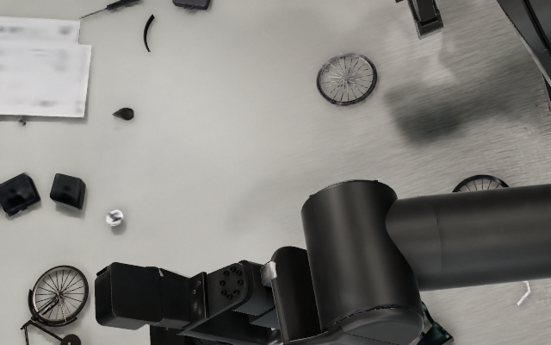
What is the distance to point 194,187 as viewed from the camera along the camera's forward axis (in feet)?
4.375

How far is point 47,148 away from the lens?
1.397m

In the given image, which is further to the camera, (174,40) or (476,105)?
(174,40)

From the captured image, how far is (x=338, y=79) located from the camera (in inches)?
52.96

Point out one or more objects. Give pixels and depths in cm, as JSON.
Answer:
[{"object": "small black screwdriver", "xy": [115, 4], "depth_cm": 144.6}, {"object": "spoked wheel", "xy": [359, 55], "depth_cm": 134.7}, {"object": "black bicycle model", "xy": [71, 339], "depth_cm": 127.7}, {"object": "black box", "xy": [70, 187], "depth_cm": 134.8}]

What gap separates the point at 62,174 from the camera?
4.454ft

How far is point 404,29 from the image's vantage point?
4.433 feet

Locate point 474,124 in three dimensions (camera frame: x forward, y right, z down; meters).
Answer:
(1.286, 0.211, -0.051)

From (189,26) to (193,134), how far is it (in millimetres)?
142

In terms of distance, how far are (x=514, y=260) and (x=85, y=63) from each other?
0.670m

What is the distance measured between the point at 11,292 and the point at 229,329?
1.305ft

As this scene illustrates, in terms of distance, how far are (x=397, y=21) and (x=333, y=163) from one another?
7.20 inches

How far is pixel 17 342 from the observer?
1.308 m

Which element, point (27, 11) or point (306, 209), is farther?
point (27, 11)

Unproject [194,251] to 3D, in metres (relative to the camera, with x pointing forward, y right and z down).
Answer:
(1.303, -0.087, 0.085)

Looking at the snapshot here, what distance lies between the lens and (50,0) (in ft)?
4.856

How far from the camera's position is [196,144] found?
1.354 metres

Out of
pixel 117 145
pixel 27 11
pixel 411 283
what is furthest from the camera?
pixel 27 11
